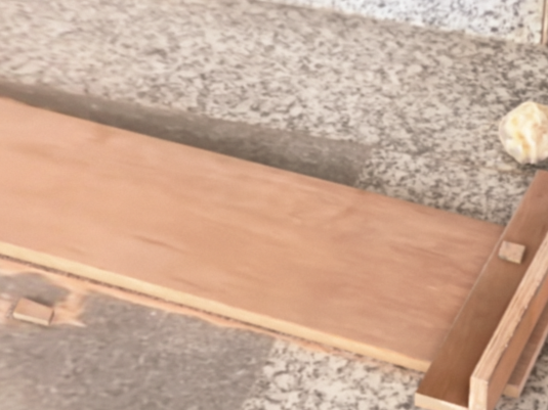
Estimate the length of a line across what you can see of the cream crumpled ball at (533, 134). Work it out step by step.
Real span ≈ 7.8 cm
Opposite edges: (518, 106), (545, 157)
Apparent span = √((545 - 518)² + (157 - 106)²) = 58 px
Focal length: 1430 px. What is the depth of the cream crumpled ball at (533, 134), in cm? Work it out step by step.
Distance = focal length × real span / apparent span = 1430 × 7.8 / 58 = 192.3 cm
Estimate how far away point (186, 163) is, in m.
1.865
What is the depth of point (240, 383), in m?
1.603
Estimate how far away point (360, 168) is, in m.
1.905
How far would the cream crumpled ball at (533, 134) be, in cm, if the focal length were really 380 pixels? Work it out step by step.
Distance = focal length × real span / apparent span = 380 × 7.8 / 58 = 51.1 cm
